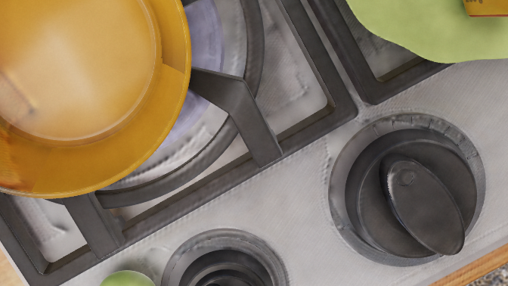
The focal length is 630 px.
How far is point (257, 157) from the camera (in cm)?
21.6
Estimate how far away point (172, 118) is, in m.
0.18
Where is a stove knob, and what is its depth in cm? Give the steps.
Position in the image: (403, 213)
Opposite edges: (349, 172), (473, 213)
Size in the image = √((473 - 349)² + (213 - 172)²) = 131 px
Physical size ≈ 4.6 cm
Depth = focal length · physical size / size in the image = 630 · 4.6 / 131 = 22.1 cm
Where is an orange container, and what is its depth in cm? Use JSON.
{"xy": [35, 31], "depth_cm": 20.5}
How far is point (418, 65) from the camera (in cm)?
22.2
